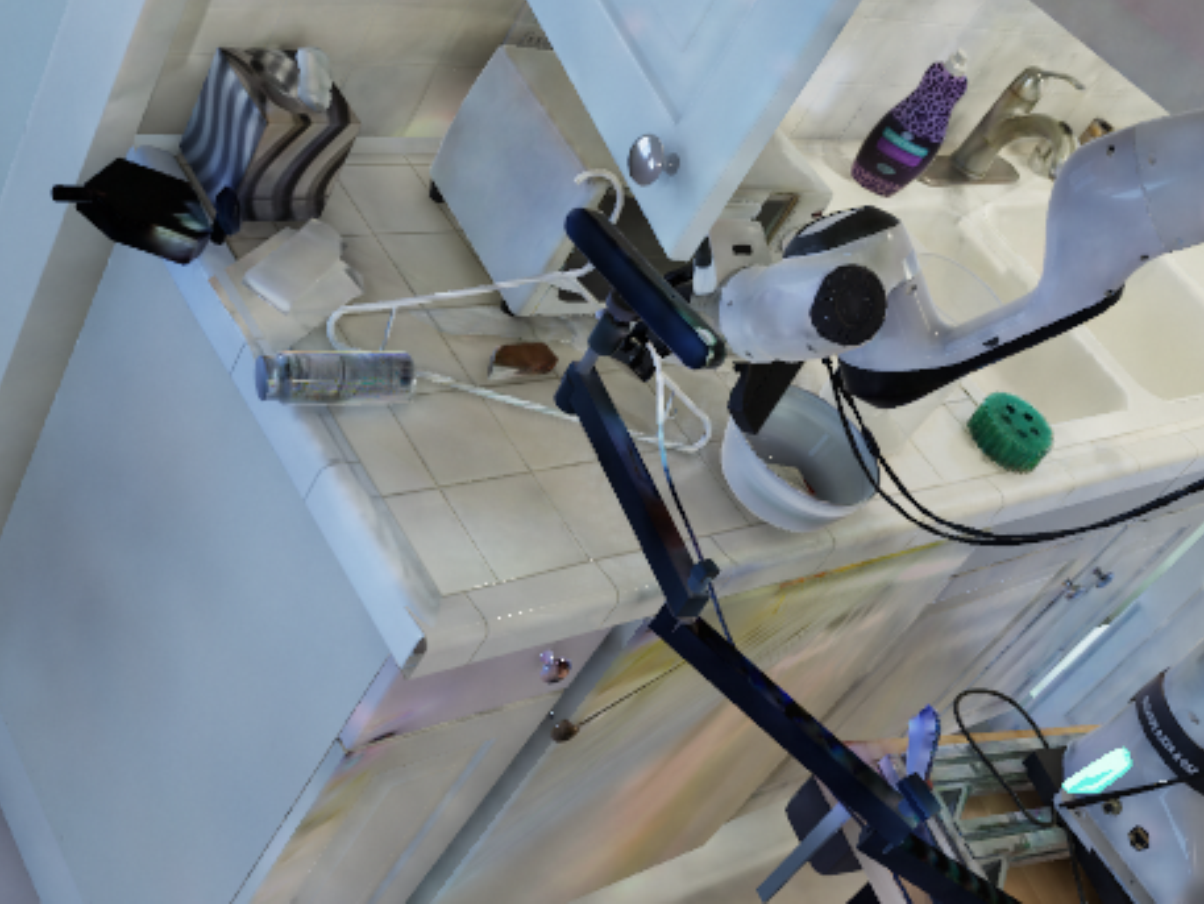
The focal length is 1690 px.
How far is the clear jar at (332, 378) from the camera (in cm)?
162.7
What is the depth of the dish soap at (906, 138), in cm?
236.6
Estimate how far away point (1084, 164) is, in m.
1.368
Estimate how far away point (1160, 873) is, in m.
1.559
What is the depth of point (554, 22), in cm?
121.0
